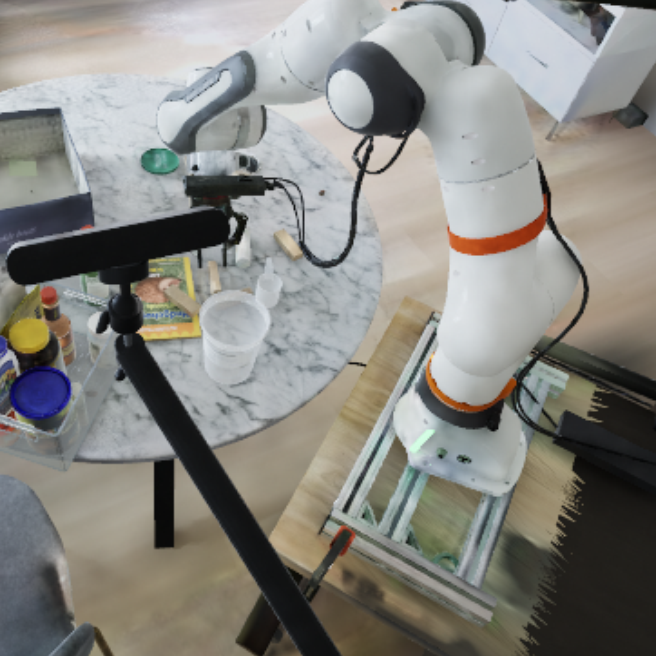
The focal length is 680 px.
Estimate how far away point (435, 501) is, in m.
1.121
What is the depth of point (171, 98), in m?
1.048
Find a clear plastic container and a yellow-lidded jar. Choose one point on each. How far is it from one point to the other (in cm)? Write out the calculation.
Clear plastic container: pixel (234, 354), depth ≈ 108.7 cm
Yellow-lidded jar: pixel (24, 359), depth ≈ 100.0 cm
Difference across the image ≈ 30.7 cm
Depth difference = 108.7 - 100.0 = 8.7 cm
Straight-line distance = √(difference across the image² + depth difference²) = √(30.7² + 8.7²) = 31.9 cm
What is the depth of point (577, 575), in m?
1.069
